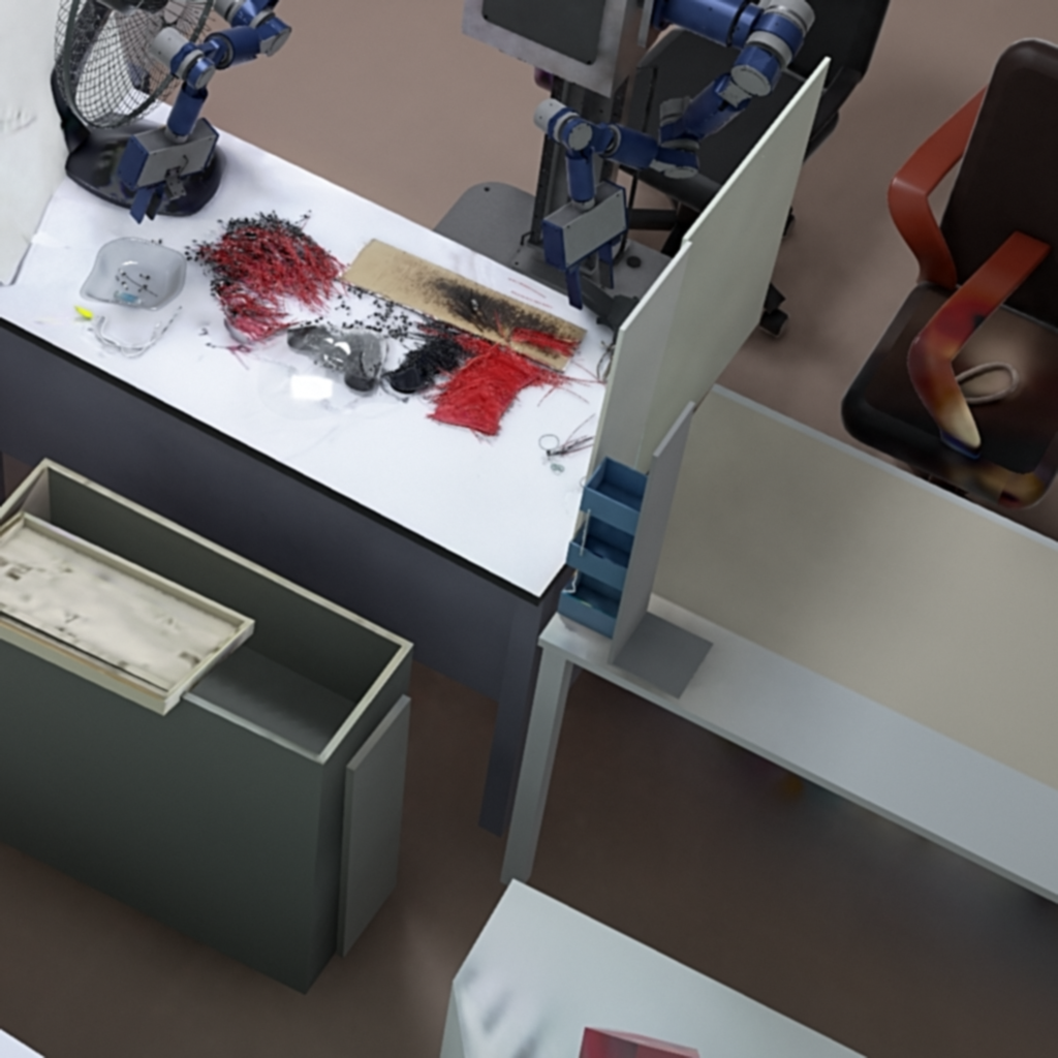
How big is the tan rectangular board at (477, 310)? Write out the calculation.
Actual span ≈ 41.8 cm
Opposite edges: (352, 258), (575, 351)
Apparent span = √((575 − 352)² + (351 − 258)²) = 242 px
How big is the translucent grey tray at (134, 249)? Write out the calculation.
Actual span ≈ 15.3 cm
Opposite edges: (93, 266), (184, 280)
Apparent span = √((184 − 93)² + (280 − 266)²) = 92 px
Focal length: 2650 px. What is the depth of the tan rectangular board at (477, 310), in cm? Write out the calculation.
Distance from the camera = focal length × actual span ÷ apparent span = 2650 × 41.8 ÷ 242 = 457.7 cm
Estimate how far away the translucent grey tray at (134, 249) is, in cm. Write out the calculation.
Distance from the camera = focal length × actual span ÷ apparent span = 2650 × 15.3 ÷ 92 = 440.7 cm
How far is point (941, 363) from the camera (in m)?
4.619
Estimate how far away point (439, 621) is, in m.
4.360
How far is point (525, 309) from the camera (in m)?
4.479
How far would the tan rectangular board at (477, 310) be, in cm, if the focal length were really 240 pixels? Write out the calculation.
Distance from the camera = focal length × actual span ÷ apparent span = 240 × 41.8 ÷ 242 = 41.5 cm
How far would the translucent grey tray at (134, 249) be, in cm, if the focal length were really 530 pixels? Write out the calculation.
Distance from the camera = focal length × actual span ÷ apparent span = 530 × 15.3 ÷ 92 = 88.1 cm
